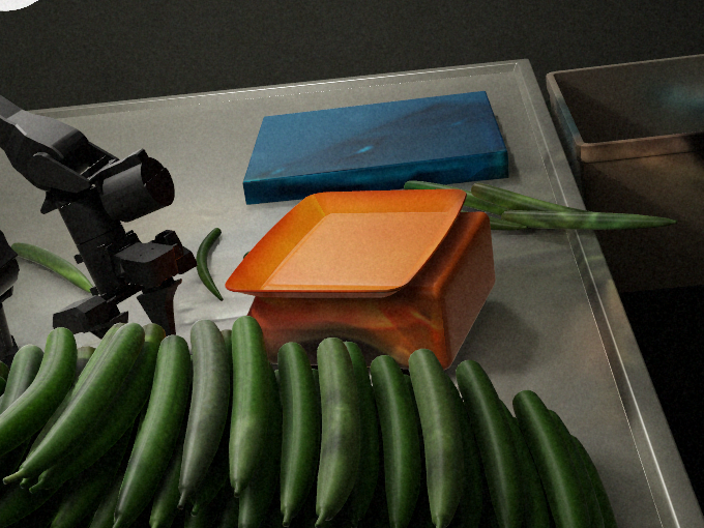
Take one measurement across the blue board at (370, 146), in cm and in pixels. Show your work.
Physical size ≈ 40.3 cm
Endpoints: (249, 160), (500, 133)
Size in the image = √((500 - 249)² + (160 - 133)²) = 252 px
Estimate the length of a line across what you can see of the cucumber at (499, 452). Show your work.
Physical size ≈ 2.9 cm
Endpoints: (481, 458), (516, 448)
Size in the image = √((516 - 481)² + (458 - 448)²) = 36 px
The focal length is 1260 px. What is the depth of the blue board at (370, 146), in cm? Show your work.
Depth = focal length × physical size / size in the image = 1260 × 40.3 / 252 = 201.5 cm
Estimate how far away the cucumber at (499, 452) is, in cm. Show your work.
Depth = focal length × physical size / size in the image = 1260 × 2.9 / 36 = 101.5 cm
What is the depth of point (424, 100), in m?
2.206
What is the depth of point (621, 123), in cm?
237.9
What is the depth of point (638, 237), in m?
2.028
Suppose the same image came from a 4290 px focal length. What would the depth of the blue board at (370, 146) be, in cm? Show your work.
Depth = focal length × physical size / size in the image = 4290 × 40.3 / 252 = 686.1 cm
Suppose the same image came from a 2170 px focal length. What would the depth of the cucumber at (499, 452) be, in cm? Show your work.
Depth = focal length × physical size / size in the image = 2170 × 2.9 / 36 = 174.8 cm
